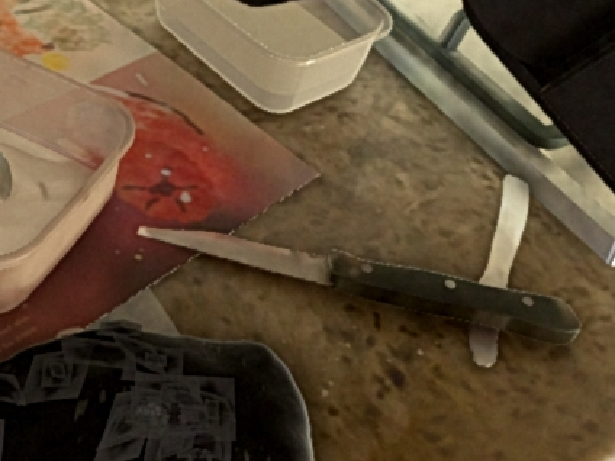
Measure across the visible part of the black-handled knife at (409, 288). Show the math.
Physical span ~ 23.0 cm
Edge pixels: (139, 228), (580, 326)
Span in pixels = sqrt((580 - 139)**2 + (326 - 228)**2) = 452 px
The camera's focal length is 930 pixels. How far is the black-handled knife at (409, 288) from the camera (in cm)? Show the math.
Distance = focal length * physical span / span in pixels = 930 * 23.0 / 452 = 47.3 cm
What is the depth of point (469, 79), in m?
0.609
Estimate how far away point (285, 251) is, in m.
0.488
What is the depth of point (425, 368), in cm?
45.4
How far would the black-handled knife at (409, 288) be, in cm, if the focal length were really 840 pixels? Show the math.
Distance = focal length * physical span / span in pixels = 840 * 23.0 / 452 = 42.7 cm
